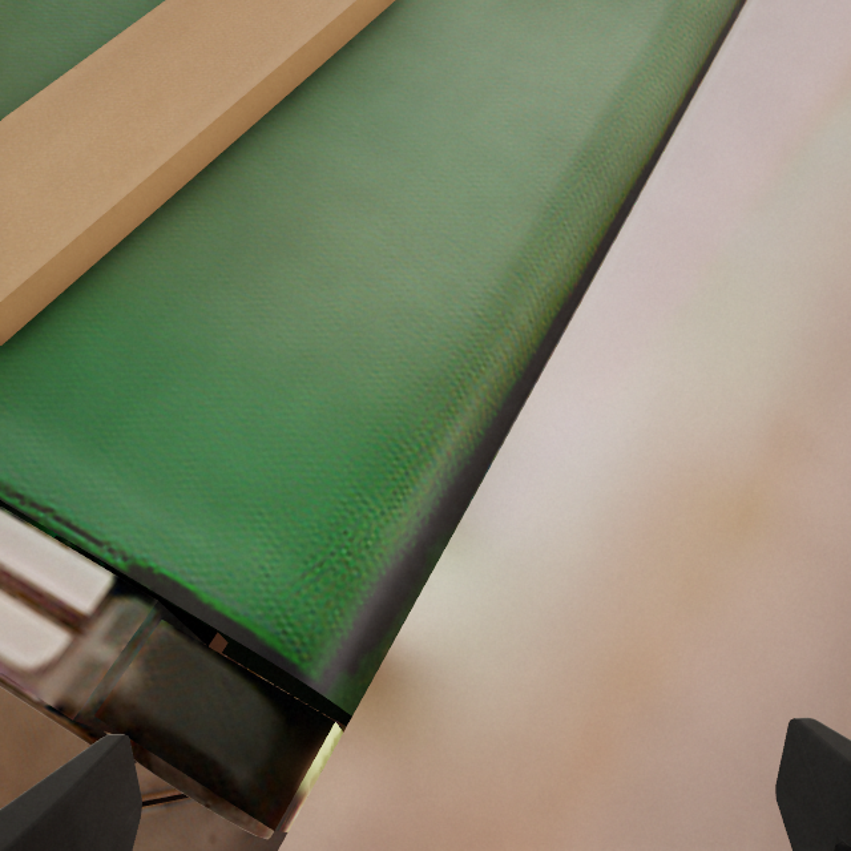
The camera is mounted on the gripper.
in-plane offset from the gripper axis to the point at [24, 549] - left 14.4 cm; down 5.7 cm
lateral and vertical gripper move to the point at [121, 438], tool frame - left 12.3 cm; down 3.4 cm
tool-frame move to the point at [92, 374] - left 14.1 cm; down 1.5 cm; forward 21.7 cm
